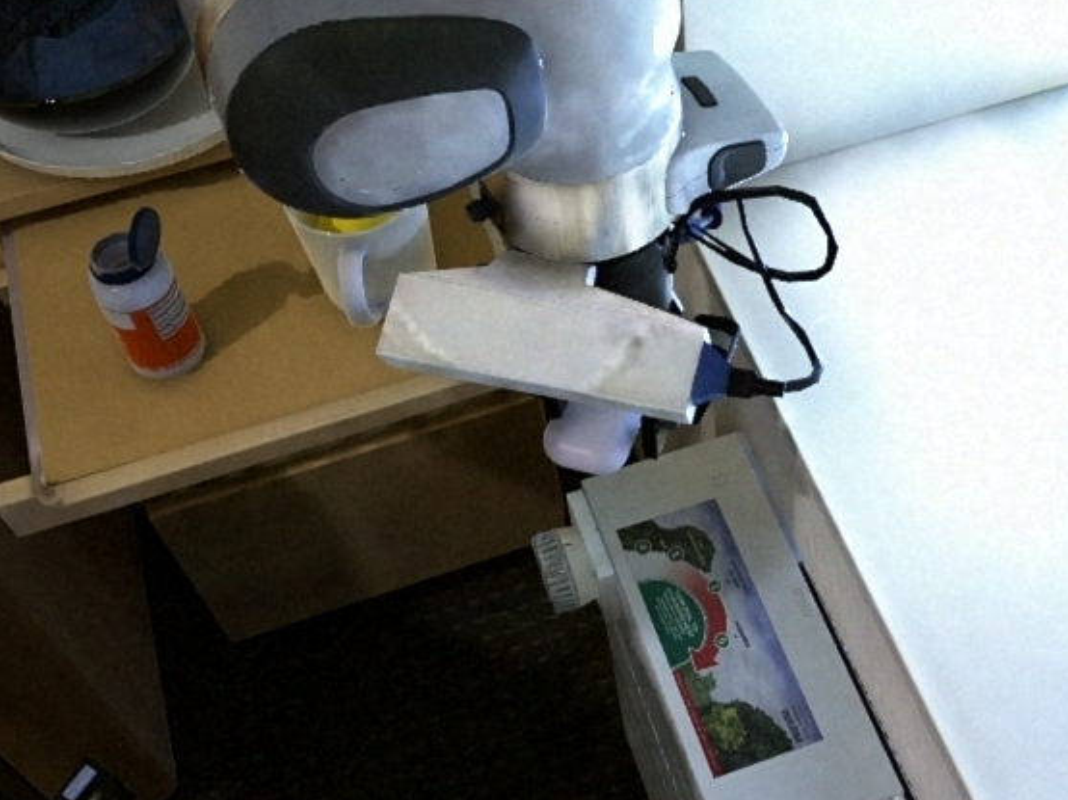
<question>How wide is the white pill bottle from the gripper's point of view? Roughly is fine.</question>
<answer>Around 5 centimeters across.</answer>
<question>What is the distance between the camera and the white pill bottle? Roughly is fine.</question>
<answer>Depth: 93 centimeters.</answer>
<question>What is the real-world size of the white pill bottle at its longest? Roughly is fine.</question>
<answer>My estimate is 11 centimeters.</answer>
